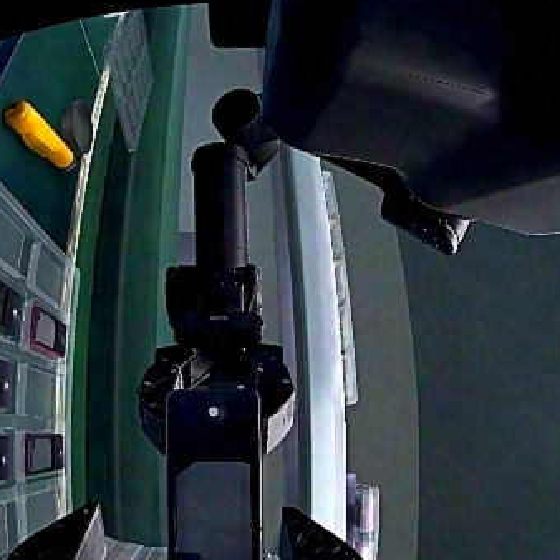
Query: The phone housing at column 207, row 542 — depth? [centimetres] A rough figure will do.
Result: 17 centimetres.
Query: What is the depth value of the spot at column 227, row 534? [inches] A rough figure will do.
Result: 7 inches.
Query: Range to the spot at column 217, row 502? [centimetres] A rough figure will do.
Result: 18 centimetres.
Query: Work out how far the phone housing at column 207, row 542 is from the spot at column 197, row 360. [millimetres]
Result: 149 millimetres.
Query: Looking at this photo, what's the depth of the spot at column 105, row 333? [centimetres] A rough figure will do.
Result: 86 centimetres.
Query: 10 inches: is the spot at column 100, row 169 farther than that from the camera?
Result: Yes.
